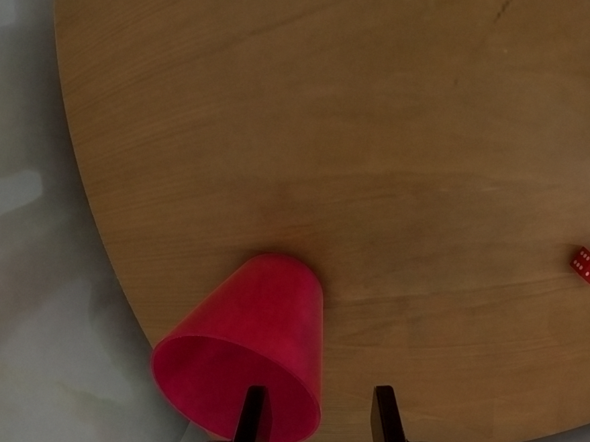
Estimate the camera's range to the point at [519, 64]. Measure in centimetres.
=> about 12 cm
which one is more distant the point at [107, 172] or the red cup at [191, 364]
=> the point at [107, 172]
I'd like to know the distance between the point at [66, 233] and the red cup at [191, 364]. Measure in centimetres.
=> about 17 cm
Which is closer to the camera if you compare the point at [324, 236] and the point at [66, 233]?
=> the point at [324, 236]
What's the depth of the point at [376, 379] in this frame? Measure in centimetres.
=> about 21 cm
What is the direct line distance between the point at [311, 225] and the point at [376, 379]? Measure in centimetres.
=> about 13 cm
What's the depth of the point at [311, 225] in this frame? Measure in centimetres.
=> about 18 cm
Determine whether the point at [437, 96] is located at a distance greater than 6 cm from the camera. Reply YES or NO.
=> YES
